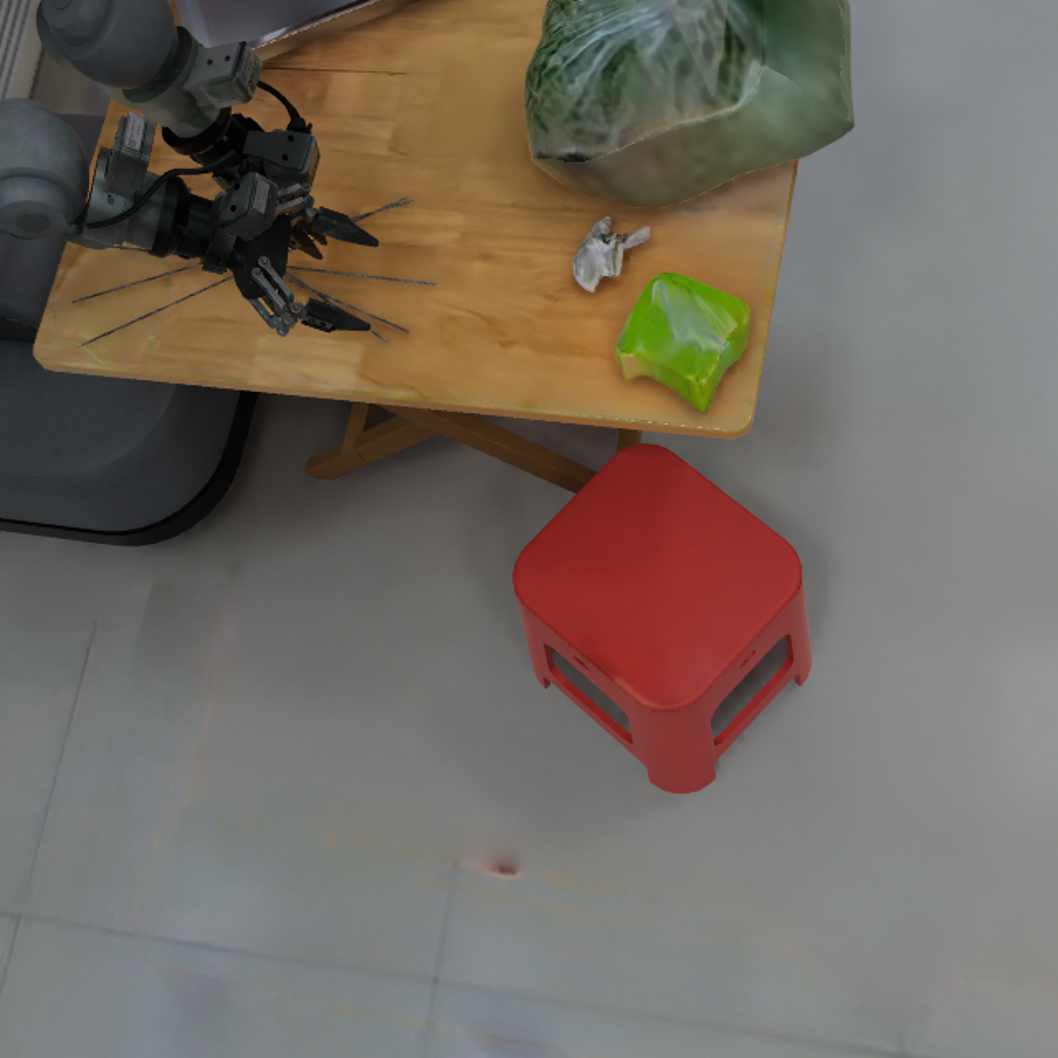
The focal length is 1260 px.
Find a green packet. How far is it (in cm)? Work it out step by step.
Position in the image: (678, 344)
Edges: (628, 316), (734, 361)
Apparent span = sqrt((734 - 628)**2 + (361 - 316)**2) = 115 px
True span ~ 10.9 cm
Distance from the camera = focal length * true span / apparent span = 1260 * 10.9 / 115 = 119.4 cm
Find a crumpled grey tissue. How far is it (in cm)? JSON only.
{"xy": [595, 265], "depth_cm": 124.4}
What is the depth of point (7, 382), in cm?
166.3
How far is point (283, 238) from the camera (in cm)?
111.0
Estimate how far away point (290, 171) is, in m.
1.126
